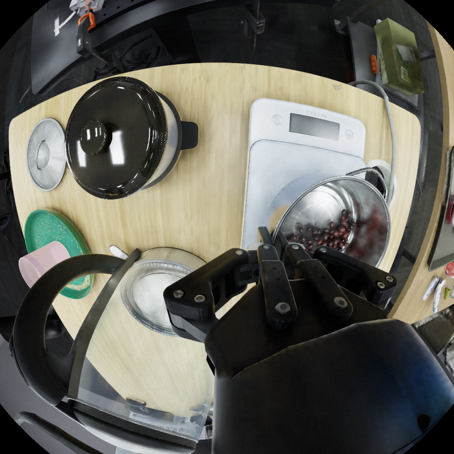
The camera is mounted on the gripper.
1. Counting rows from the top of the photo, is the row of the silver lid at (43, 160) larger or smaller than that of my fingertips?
smaller
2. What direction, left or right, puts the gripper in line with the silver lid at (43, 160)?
left
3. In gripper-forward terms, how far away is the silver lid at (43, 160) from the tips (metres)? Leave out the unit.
0.077
